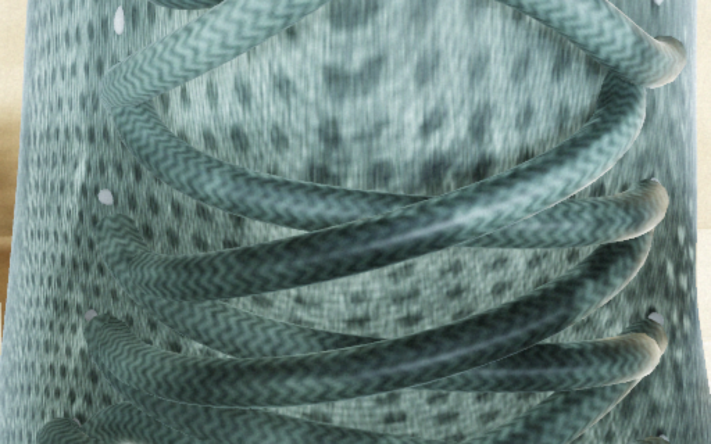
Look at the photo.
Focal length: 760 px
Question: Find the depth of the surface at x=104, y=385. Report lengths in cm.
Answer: approximately 7.4 centimetres

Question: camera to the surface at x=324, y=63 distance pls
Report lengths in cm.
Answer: approximately 6.1 centimetres

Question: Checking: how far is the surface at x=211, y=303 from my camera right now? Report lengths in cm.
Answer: approximately 6.4 centimetres

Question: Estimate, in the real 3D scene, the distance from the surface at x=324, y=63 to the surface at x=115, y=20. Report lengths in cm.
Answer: approximately 2.6 centimetres

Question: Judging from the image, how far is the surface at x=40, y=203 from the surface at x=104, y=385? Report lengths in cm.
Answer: approximately 2.4 centimetres

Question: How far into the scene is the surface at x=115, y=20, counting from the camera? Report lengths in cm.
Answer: approximately 7.4 centimetres

